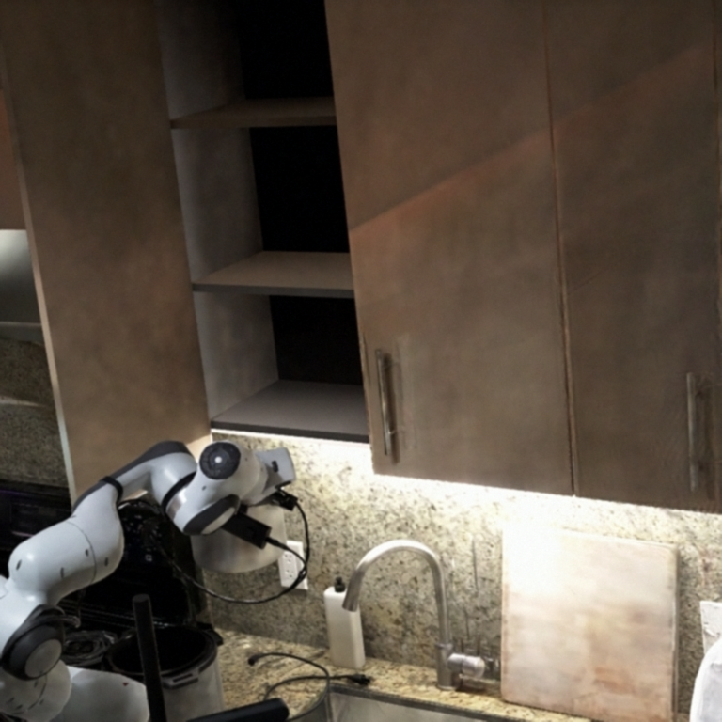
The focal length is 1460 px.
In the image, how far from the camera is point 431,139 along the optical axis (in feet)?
8.21

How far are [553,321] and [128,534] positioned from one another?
4.413 feet

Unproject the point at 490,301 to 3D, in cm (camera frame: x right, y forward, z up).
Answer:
(22.4, 253.8, 10.3)

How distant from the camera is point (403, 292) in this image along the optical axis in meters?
2.62

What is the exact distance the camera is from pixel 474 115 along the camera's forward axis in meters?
2.45

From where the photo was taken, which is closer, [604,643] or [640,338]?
[640,338]

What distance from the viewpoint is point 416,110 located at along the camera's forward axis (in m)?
2.50

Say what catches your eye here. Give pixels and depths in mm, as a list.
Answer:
- cutting board (590, 609): 2921 mm
- black power cord (354, 678): 3180 mm
- silver faucet (450, 678): 3115 mm
- white soap bottle (350, 633): 3223 mm

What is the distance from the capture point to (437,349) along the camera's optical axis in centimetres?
262.0

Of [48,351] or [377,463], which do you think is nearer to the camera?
[48,351]

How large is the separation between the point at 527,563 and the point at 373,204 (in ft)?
2.79

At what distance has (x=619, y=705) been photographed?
2.91 m

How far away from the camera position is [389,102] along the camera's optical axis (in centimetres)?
252.0

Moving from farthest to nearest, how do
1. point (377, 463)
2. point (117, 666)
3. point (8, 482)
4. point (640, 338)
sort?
point (8, 482)
point (117, 666)
point (377, 463)
point (640, 338)

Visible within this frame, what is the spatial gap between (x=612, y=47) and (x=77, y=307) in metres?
1.03

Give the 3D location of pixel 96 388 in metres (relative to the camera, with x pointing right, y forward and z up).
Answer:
(-0.480, 2.653, -0.050)

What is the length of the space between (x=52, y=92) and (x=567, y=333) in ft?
3.19

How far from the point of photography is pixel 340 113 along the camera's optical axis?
8.445ft
